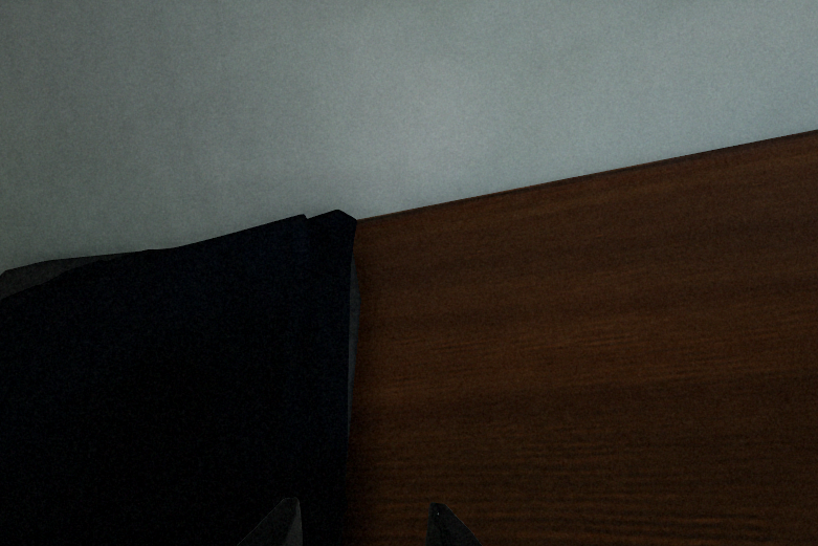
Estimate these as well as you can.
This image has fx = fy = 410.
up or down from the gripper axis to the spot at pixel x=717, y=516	Down
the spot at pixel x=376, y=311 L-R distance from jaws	Right: 0.005 m
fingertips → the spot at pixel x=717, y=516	0.116 m
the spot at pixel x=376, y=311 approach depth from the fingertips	0.140 m
